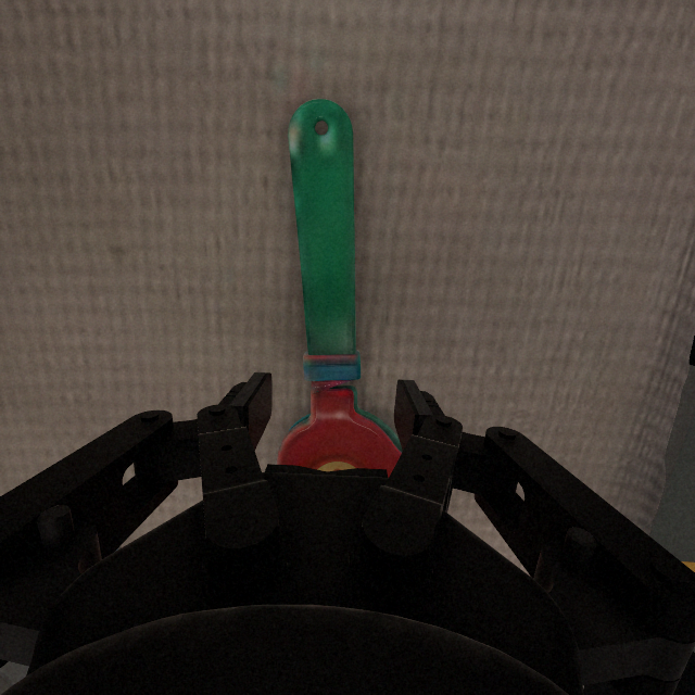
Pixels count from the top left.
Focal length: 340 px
Which one's further back, the surface at (305, 491) or the surface at (240, 396)?

the surface at (240, 396)

Could you estimate how far the surface at (175, 436) is from the camera (inches)?

4 inches

Along the viewing direction, how far away is the surface at (575, 519) (inches)?

3 inches

Of the two, the surface at (302, 538) and the surface at (110, 642), which is closest to the camera?

the surface at (110, 642)

Tell me the distance between the surface at (302, 538) and the surface at (575, 519). I need it in inches.

2 inches

Say whether the surface at (38, 580) is located less than 1 inch from the camera that shot this.

no

